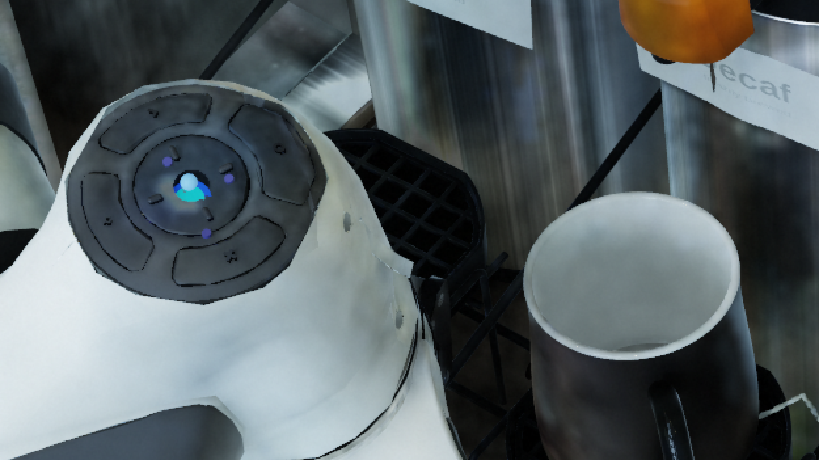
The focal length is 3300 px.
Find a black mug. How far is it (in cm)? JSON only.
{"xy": [662, 414], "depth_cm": 120.5}
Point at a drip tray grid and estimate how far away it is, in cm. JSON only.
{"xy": [430, 254], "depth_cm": 138.1}
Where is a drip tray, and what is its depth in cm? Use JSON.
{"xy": [461, 270], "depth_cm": 137.3}
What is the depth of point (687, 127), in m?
1.28
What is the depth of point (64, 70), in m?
1.35
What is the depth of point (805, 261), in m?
1.29
